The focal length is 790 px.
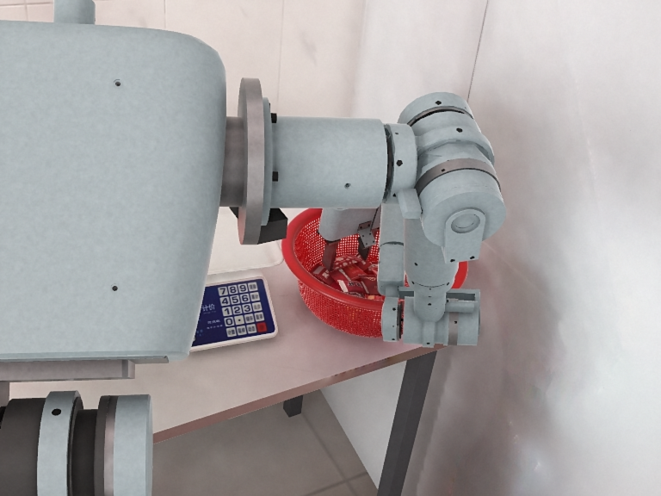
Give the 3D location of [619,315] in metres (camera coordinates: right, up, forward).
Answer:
(0.443, -0.104, 1.204)

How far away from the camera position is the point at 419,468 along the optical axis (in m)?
1.851

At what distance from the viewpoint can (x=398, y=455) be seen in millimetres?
1725

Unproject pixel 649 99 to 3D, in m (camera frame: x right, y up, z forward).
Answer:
(0.438, 0.204, 1.080)

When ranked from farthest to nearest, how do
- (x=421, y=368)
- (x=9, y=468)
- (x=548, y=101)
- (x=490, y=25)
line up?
(x=421, y=368)
(x=490, y=25)
(x=548, y=101)
(x=9, y=468)

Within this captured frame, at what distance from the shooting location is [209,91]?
0.720 meters

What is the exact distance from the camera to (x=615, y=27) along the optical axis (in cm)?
110.7

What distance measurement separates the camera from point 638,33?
3.530 ft

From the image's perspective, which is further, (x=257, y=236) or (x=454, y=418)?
(x=454, y=418)

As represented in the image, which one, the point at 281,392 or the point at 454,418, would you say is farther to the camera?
the point at 454,418

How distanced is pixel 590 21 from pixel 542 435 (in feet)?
2.379

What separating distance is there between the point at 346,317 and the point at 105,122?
78.0 cm

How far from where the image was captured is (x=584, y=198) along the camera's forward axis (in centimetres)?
122.1

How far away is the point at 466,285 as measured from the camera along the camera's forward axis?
1.545 metres

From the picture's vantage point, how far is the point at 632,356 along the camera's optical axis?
1.197m

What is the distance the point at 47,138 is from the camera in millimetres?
668

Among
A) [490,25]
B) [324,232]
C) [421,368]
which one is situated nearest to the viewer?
[490,25]

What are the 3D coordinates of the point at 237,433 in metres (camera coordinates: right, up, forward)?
(-0.257, -0.515, 2.180)

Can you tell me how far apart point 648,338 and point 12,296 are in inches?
35.48

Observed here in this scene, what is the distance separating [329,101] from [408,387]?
2.230 ft

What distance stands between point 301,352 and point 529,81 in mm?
603

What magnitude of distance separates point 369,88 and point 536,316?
2.211 feet

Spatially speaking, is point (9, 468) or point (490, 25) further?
point (490, 25)
